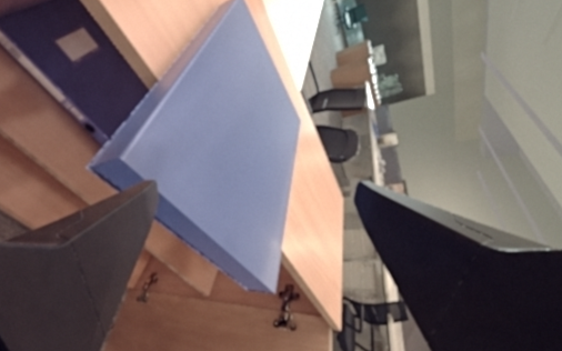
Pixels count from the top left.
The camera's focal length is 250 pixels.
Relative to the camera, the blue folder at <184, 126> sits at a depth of 198 millimeters.
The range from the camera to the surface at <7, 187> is 614 millimeters.
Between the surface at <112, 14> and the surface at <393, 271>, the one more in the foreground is the surface at <393, 271>.
